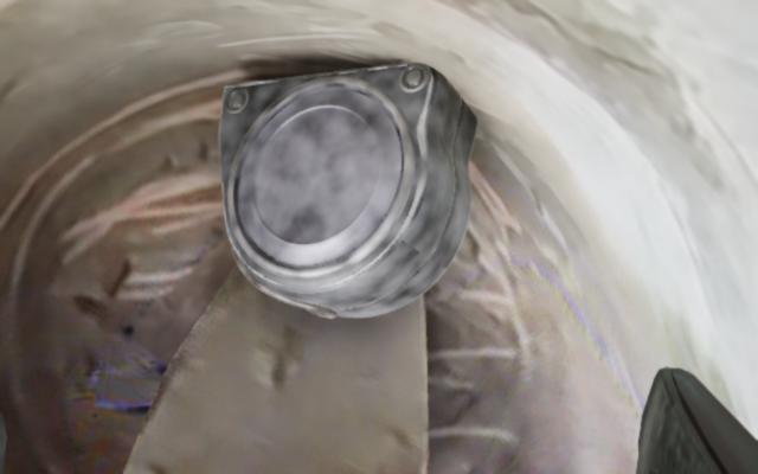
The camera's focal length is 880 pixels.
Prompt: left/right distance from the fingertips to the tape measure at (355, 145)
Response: Right: 2 mm

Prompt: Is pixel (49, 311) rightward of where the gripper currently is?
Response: No

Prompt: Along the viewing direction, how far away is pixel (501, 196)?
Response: 290 mm

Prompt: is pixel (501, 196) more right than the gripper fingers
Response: Yes

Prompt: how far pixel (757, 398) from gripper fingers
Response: 113 mm

